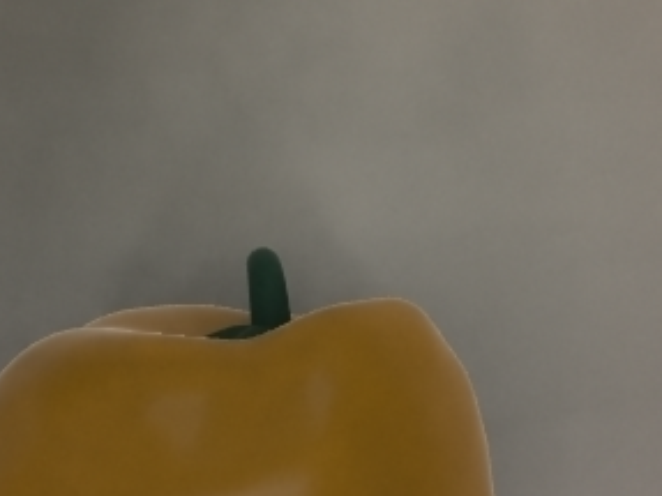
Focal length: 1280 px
Distance of point [593, 259] from the lens? Use centimeters. A rough figure will do. Don't use digits. -> Twenty-one centimetres
Based on this photo, what's the distance between point [547, 123] and point [593, 259]? Use centimeters. A rough figure will do. Don't use digits. -> Two centimetres
Kindly provide the distance between point [324, 314] and point [158, 317]. Use centimeters. A rough figure will do. Don't use digits. -> Four centimetres
From this vantage point, how far off is point [367, 204]? Use centimeters. A rough figure will do. Don't use digits. -> Twenty-one centimetres
If I'm looking through this camera, how far away is point [425, 54]? Use centimeters. A rough figure will do. Don't use digits. -> Twenty-one centimetres
Work out whether point [547, 123] or point [324, 314] is the more distant one. -> Point [547, 123]
